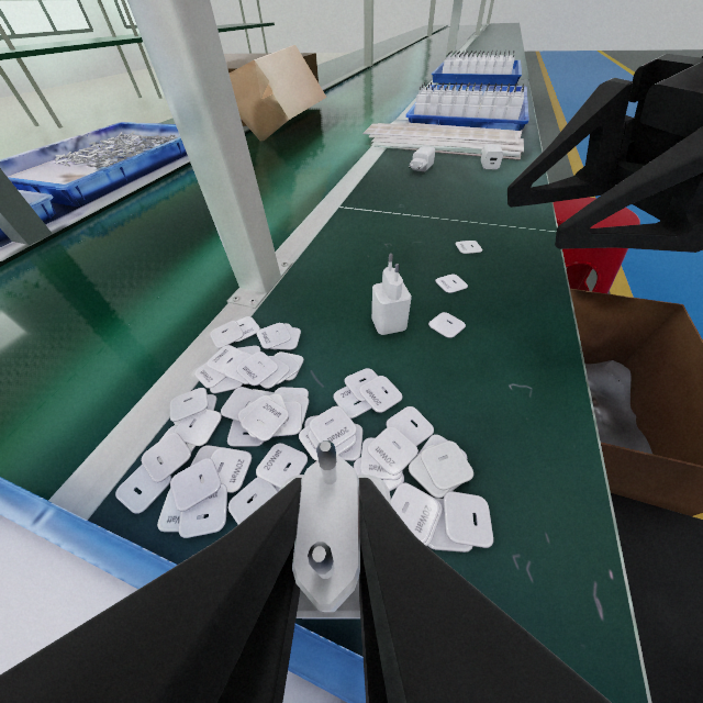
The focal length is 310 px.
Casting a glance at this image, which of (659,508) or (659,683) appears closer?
(659,683)

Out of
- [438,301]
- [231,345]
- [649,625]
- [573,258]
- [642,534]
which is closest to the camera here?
[231,345]

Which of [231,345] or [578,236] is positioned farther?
[231,345]

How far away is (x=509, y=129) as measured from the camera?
0.793 m

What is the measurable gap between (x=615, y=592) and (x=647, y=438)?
925 mm

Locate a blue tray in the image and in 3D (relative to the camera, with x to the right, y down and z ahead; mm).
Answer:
(112, 547), at (-140, 115, 181)

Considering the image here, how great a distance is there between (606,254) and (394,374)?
4.030 feet

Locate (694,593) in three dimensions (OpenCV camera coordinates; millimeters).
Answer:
(629, 444, 565)

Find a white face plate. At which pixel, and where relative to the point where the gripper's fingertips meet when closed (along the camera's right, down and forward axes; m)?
(413, 414), offset (0.058, 0.014, 0.180)

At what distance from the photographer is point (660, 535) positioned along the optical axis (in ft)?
2.056

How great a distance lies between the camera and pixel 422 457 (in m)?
0.233

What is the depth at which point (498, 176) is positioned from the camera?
0.611m

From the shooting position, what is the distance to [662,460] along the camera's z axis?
56.5 centimetres

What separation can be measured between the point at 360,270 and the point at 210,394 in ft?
0.791

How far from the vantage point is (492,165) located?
2.062 ft

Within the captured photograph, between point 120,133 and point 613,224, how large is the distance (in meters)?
1.555

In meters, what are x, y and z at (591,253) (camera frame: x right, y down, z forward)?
(0.856, -0.351, 1.099)

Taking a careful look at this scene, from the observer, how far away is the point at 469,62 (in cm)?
126.9

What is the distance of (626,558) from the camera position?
1.978 ft
